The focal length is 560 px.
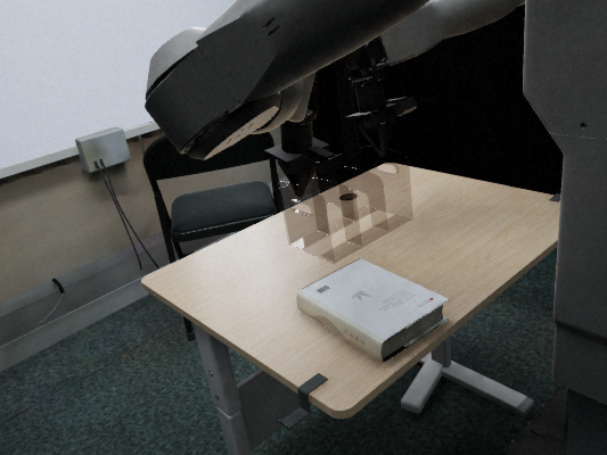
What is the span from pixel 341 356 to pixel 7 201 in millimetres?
1625

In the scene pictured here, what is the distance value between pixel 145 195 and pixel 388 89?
48.54 inches

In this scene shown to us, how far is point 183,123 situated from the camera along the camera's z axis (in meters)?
0.50

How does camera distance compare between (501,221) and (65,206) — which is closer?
(501,221)

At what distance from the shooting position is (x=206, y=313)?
1013mm

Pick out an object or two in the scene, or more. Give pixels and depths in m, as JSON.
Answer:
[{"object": "hardcover book", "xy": [363, 290], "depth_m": 0.935}, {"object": "transparent book stand", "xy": [370, 195], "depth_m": 1.153}]

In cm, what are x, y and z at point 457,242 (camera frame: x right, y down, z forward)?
(31.1, 3.1, 112.3)

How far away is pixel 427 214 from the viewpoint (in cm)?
126.1

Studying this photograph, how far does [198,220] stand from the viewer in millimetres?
1967

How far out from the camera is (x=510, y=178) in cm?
238.6

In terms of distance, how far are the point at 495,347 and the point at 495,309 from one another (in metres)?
0.21

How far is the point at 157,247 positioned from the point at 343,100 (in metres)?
1.05

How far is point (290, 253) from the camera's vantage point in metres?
1.18

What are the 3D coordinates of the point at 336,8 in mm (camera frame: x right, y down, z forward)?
(26, -173, 439)

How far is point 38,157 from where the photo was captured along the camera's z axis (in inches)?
79.97

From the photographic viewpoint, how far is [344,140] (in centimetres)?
262.7

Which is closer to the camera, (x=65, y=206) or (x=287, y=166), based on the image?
(x=287, y=166)

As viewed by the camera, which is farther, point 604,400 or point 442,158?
point 442,158
